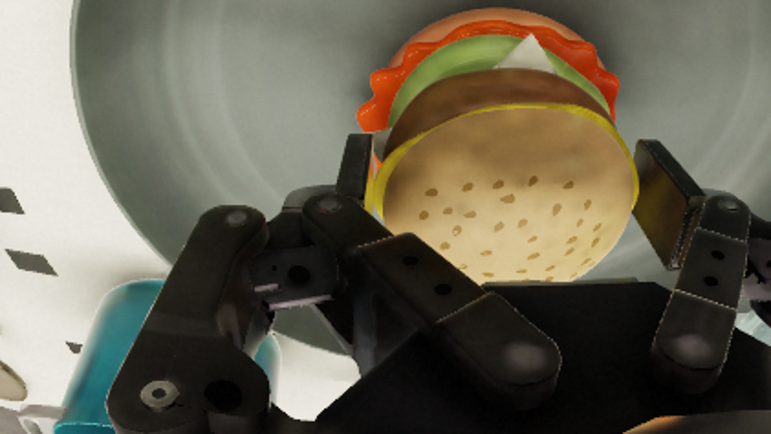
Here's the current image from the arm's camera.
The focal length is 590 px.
Operator: How long is a straight line from the fingertips to the spot at pixel column 66, row 301? Use centimetres.
Robot: That's about 26.4 cm.
Operator: Nearer to the end effector: the spot at pixel column 284, row 356 or the spot at pixel column 26, row 94?
Robot: The spot at pixel column 26, row 94.
